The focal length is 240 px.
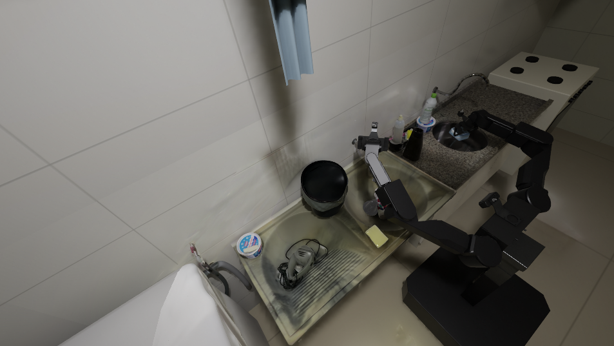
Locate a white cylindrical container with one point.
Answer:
[422,119]

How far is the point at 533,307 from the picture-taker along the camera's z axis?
1.39 meters

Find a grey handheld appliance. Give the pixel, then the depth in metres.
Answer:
(305,256), 1.281 metres

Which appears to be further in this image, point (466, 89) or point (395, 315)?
point (466, 89)

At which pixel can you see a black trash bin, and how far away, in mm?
(322,195), 1172 mm

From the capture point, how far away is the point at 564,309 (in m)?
1.56

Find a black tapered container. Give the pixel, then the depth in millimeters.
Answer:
(415,150), 1486 millimeters

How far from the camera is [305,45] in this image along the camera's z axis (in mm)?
538

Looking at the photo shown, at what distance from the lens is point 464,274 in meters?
1.56

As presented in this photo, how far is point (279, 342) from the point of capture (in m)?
1.64

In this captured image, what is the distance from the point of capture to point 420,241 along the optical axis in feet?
6.11

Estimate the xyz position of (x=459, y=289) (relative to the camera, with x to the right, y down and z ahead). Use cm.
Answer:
(95.3, 73.0, 150.4)

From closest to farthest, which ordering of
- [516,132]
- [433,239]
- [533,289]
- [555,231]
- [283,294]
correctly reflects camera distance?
[433,239], [283,294], [516,132], [533,289], [555,231]

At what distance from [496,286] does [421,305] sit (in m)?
0.44

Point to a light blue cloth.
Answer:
(294, 55)

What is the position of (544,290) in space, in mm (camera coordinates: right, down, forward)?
(1631, 805, 1647)

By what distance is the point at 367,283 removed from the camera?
5.978 ft

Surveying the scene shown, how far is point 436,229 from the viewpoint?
976 millimetres

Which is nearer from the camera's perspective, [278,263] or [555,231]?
[278,263]

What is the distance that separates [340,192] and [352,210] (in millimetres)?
334

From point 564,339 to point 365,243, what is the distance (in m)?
1.46

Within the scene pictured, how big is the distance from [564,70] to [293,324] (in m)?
2.70
